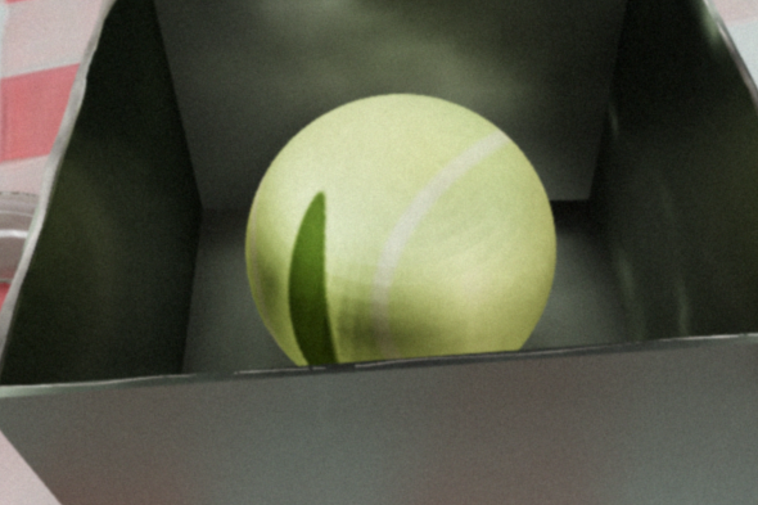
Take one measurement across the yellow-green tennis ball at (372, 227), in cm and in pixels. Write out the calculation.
Real size ~ 5.7 cm
Opposite edges: (246, 237), (552, 215)
Apparent size = sqrt((552 - 246)**2 + (237 - 215)**2) = 307 px
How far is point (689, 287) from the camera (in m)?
0.160
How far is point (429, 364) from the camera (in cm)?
10.5
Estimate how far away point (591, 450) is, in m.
0.123
